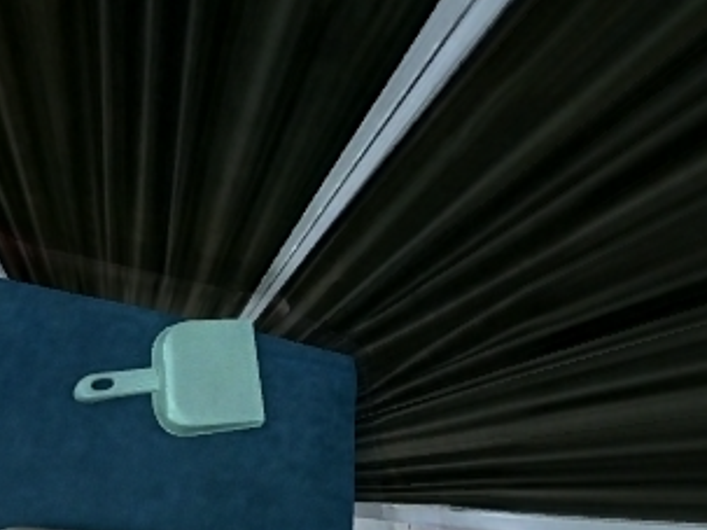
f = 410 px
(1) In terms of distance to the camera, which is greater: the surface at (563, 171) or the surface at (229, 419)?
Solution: The surface at (229, 419).
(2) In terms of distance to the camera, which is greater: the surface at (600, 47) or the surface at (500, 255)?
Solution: The surface at (500, 255).
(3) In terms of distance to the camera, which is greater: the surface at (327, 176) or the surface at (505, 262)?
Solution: The surface at (327, 176).
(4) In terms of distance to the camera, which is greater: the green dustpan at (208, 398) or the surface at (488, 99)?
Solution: The green dustpan at (208, 398).
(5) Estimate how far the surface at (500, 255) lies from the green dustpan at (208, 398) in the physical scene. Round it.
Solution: 0.37 metres.
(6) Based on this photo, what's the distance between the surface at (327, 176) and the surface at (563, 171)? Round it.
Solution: 0.27 metres.
